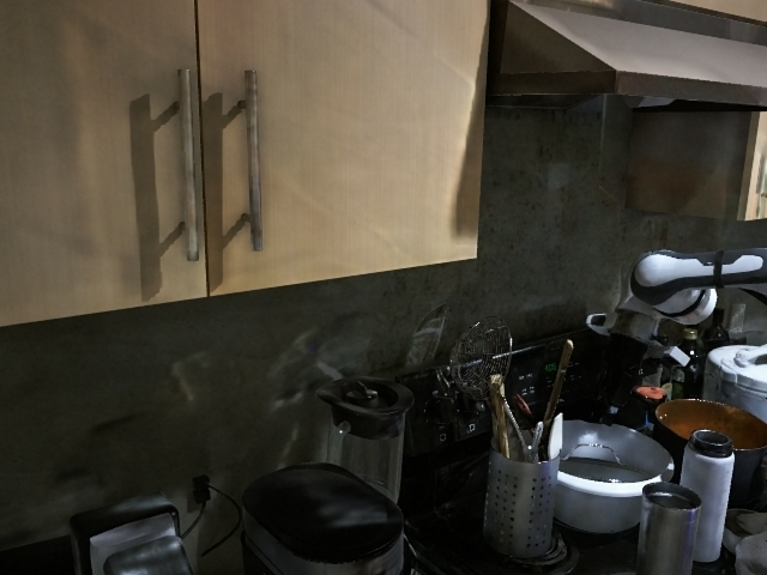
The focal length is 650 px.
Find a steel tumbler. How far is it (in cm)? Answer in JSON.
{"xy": [668, 501], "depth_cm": 98.6}
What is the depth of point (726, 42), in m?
1.149
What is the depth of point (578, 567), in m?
1.113
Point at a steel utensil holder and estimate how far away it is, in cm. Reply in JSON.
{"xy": [523, 472], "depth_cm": 106.6}
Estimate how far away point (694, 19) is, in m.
1.098
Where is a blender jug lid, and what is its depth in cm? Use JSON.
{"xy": [376, 407], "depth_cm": 106.0}
